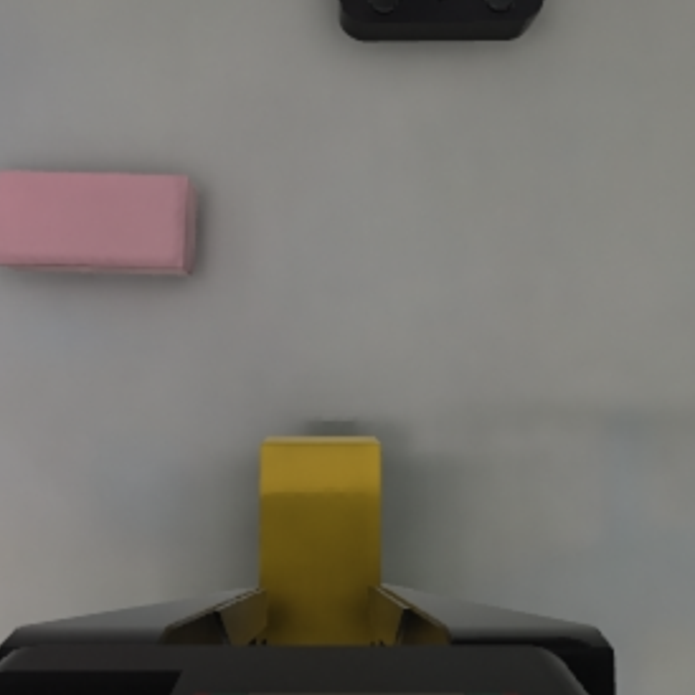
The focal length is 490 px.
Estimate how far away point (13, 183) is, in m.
0.160
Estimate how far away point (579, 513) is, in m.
0.167
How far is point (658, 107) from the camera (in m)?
0.173
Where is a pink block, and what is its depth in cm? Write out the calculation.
Pixel: (148, 229)
Opposite edges: (92, 271), (95, 173)
Size in pixels = √((95 - 92)² + (271 - 173)²) = 98 px
Real size ≈ 3.2 cm
Depth = focal length · real size / size in pixels = 490 · 3.2 / 98 = 16.0 cm
